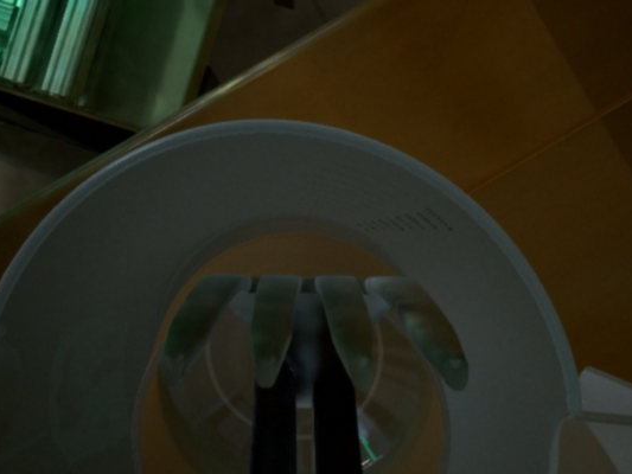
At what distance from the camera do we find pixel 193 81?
1.205ft

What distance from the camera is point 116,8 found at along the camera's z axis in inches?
13.55

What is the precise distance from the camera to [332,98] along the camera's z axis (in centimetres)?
25.8

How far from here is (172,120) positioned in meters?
0.257

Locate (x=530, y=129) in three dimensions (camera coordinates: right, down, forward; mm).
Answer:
(84, -42, 259)

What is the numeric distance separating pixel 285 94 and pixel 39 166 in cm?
100.3

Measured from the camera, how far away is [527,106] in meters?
0.259

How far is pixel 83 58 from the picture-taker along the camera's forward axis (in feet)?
1.055

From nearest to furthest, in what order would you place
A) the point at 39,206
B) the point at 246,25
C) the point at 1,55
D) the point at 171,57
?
1. the point at 39,206
2. the point at 1,55
3. the point at 171,57
4. the point at 246,25

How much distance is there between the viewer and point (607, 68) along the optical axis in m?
0.260

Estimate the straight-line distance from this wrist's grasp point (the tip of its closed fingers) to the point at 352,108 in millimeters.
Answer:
154

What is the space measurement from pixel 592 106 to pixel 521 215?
0.168 ft

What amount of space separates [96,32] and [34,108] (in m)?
0.461

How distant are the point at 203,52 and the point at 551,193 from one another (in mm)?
211

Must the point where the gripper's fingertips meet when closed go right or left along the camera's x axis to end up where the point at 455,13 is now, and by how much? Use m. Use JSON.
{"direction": "right", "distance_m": 0.057}

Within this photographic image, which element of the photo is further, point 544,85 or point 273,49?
point 273,49

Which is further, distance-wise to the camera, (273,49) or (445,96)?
(273,49)

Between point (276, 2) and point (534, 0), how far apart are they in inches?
12.95

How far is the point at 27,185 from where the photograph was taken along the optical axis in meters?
1.137

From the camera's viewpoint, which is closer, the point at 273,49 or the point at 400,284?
the point at 400,284

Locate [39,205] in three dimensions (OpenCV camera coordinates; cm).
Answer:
(-11.0, -1.2, 25.5)

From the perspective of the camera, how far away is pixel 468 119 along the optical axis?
0.849 feet

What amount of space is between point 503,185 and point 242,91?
0.109m

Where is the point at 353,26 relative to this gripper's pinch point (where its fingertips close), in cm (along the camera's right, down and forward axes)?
(1.7, -11.1, 13.2)

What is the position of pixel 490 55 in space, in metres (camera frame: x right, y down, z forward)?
(0.069, -0.072, 0.259)

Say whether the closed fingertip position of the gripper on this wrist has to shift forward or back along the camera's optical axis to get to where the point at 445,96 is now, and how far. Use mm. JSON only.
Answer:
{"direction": "forward", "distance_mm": 132}

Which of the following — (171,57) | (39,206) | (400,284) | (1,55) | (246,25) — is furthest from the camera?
(246,25)
